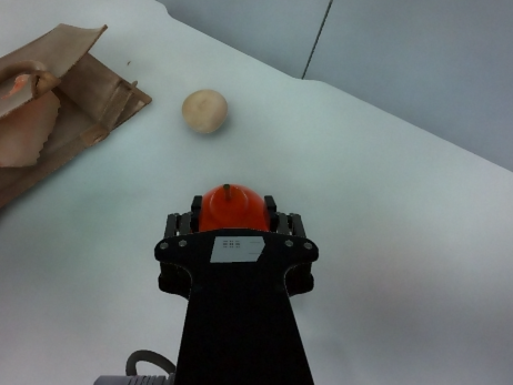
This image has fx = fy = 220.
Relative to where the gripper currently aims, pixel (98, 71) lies 21.3 cm to the left and 12.2 cm up.
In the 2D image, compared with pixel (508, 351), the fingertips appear higher.
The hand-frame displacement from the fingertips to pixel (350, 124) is 18.6 cm to the right, 4.2 cm up and 17.6 cm forward.
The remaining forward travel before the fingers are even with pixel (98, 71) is 21.4 cm.
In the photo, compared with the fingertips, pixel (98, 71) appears higher.
